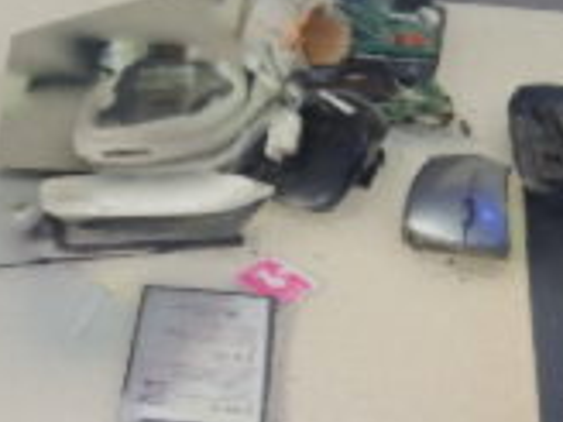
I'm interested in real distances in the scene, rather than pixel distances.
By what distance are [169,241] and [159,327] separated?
71mm

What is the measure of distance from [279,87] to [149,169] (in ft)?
0.249

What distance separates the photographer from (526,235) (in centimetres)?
97.2

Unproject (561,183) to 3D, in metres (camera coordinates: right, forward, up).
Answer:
(0.141, 1.004, 0.014)

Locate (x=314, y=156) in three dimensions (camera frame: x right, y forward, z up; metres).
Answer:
(0.016, 0.973, 0.027)

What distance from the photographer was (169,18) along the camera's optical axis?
1090 millimetres

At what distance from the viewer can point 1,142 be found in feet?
3.234

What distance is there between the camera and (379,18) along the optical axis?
112.1 centimetres

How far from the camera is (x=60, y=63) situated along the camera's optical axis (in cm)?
103.8

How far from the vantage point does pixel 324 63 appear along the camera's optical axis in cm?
106.5

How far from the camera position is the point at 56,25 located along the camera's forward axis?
41.96 inches

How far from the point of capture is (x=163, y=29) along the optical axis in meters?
1.079

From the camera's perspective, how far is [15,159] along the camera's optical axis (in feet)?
3.205

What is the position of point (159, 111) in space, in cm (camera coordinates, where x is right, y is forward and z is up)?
(-6.0, 95.3, 4.9)
